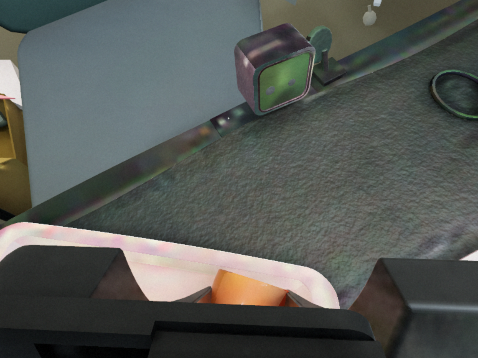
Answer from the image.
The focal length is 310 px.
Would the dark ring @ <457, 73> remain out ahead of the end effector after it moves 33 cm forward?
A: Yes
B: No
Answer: B
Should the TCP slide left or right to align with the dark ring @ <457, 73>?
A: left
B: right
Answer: B
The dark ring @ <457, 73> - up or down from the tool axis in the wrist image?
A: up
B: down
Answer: A
